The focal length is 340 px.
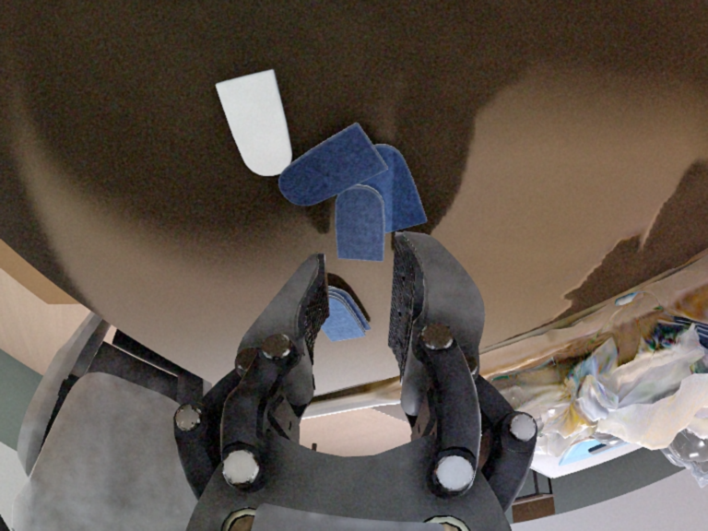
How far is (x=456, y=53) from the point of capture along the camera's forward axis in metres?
0.083

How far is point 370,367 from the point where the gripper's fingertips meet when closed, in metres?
0.111

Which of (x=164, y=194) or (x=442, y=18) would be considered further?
(x=164, y=194)

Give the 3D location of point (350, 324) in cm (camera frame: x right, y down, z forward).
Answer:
(-0.2, 3.0, 16.7)

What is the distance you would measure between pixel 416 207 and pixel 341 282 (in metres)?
0.053

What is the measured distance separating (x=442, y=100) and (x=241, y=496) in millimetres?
118

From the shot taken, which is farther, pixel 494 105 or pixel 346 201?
pixel 346 201

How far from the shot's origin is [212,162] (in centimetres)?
11.2

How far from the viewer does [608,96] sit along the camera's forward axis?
8.4 cm

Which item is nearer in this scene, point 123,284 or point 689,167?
point 689,167

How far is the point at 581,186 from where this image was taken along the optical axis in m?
0.112

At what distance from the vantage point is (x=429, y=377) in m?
0.076

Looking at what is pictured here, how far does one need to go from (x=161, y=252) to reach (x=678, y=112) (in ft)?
0.775

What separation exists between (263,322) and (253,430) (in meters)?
0.042

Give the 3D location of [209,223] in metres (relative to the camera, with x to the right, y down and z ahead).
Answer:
(-0.060, -0.018, 0.133)

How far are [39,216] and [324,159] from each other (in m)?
0.163

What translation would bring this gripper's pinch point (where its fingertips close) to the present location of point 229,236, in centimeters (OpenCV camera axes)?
(-5.6, -0.9, 0.5)

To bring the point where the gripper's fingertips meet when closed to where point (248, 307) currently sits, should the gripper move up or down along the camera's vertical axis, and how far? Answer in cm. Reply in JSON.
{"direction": "down", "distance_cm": 2.5}

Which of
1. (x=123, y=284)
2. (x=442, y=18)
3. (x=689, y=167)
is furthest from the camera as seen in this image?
(x=123, y=284)

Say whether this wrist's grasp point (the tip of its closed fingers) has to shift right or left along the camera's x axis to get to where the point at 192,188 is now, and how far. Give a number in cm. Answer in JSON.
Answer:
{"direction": "left", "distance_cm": 6.5}

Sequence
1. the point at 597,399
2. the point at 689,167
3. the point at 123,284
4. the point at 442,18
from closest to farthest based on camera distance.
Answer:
the point at 442,18, the point at 689,167, the point at 597,399, the point at 123,284

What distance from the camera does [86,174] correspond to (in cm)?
11.2

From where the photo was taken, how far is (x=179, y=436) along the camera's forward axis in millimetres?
74

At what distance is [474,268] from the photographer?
0.148 metres

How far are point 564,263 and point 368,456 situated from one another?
0.437ft

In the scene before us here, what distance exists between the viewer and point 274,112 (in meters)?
0.097

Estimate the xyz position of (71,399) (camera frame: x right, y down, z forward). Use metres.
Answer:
(-0.276, 0.131, 0.233)
